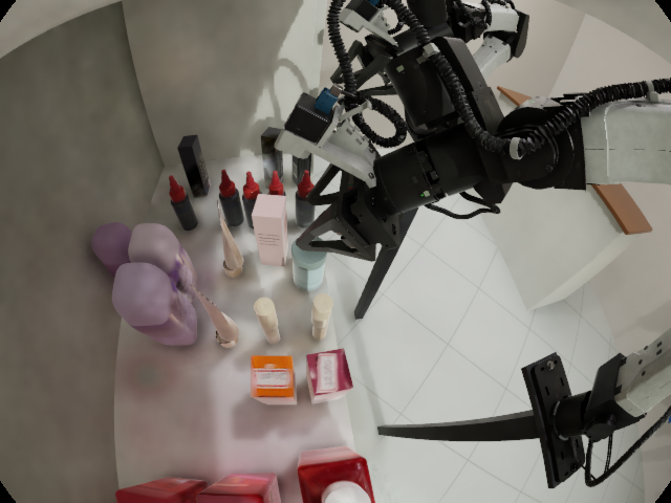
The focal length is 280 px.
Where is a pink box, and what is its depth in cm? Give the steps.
Position in the image: (271, 234)
Edges: (254, 231), (287, 229)
Apparent size = √((287 − 254)² + (231 − 229)²) = 33 px
Physical size ≈ 4.1 cm
Distance = focal length × physical size ÷ apparent size = 280 × 4.1 ÷ 33 = 34.8 cm
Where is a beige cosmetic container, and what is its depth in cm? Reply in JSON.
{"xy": [224, 326], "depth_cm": 25.5}
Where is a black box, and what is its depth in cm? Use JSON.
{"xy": [188, 151], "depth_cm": 36.2}
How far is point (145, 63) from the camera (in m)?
0.306
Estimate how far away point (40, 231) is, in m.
0.160
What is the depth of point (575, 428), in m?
0.217
